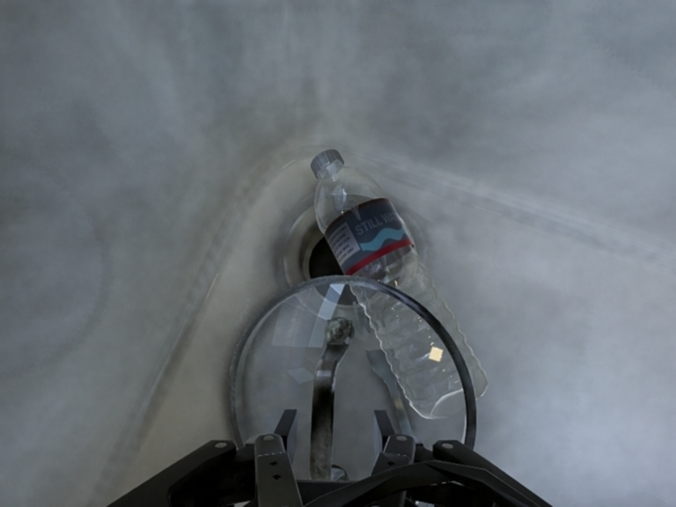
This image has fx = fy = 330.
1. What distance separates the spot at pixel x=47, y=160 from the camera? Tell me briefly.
Roughly 11.5 cm from the viewpoint.
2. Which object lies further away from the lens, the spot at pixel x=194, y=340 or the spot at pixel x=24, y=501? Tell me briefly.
I think the spot at pixel x=194, y=340.
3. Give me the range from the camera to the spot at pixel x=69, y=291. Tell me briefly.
Estimated at 14.4 cm.
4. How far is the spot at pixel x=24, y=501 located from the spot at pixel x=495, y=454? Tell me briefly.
It's about 28.4 cm.
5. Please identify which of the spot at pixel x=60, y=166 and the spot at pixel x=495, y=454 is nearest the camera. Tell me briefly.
The spot at pixel x=60, y=166 is in front.
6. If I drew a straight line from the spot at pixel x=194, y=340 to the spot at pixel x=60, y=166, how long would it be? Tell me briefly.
That's roughly 16.9 cm.
